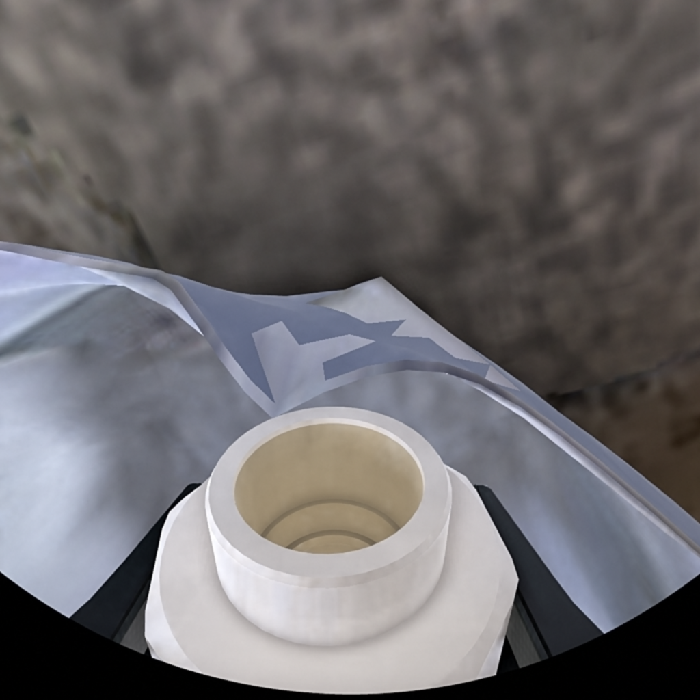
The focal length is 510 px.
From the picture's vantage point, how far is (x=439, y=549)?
75 mm

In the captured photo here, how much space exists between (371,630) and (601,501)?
2.77 inches

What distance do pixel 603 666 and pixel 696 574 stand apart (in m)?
0.09

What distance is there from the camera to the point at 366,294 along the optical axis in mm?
113

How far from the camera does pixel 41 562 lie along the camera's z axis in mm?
131

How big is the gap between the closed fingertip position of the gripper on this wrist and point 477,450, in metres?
0.05

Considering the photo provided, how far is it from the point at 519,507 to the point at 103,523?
118mm

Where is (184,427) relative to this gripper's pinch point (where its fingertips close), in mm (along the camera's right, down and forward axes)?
(-45, -13, 33)

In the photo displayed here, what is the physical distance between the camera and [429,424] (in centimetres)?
14.7

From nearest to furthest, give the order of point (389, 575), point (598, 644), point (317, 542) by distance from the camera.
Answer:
1. point (598, 644)
2. point (389, 575)
3. point (317, 542)

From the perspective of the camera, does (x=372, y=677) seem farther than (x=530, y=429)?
No

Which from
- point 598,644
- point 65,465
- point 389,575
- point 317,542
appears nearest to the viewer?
point 598,644

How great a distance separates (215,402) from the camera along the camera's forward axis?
0.476 ft

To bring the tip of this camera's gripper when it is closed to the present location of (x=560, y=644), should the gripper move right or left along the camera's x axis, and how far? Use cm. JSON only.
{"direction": "right", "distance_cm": 3.4}

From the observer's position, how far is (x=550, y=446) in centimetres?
13.6

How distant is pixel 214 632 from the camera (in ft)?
0.24

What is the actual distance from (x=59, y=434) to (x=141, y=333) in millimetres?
32

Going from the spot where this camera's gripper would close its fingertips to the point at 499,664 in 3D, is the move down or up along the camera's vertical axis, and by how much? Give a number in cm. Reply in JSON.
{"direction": "down", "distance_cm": 2.6}

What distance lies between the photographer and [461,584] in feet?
0.26

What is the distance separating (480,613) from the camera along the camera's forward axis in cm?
7.5

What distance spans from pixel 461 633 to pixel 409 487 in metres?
0.03

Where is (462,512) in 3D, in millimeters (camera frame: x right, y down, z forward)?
(21, 30, 93)

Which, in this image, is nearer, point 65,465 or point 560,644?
point 560,644

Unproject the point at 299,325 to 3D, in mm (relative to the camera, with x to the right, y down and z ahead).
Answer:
(-9, -4, 87)

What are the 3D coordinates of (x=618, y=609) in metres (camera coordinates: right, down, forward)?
(0.057, 0.055, 0.108)
